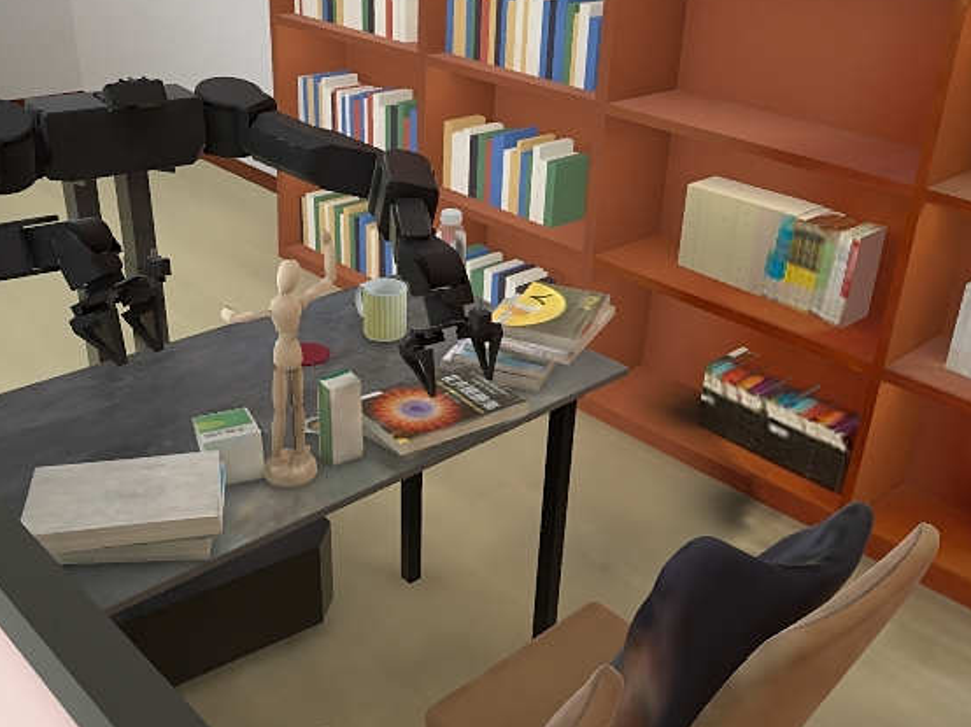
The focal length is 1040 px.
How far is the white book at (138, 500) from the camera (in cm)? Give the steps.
Actual span ~ 23.4 cm
Endpoints: (23, 512), (220, 493)
Apparent span = sqrt((220 - 23)**2 + (512 - 493)**2) = 198 px
Distance from the camera = focal length * actual span / apparent span = 1040 * 23.4 / 198 = 122.9 cm
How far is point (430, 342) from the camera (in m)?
1.547
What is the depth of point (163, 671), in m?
2.063
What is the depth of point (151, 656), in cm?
202.8
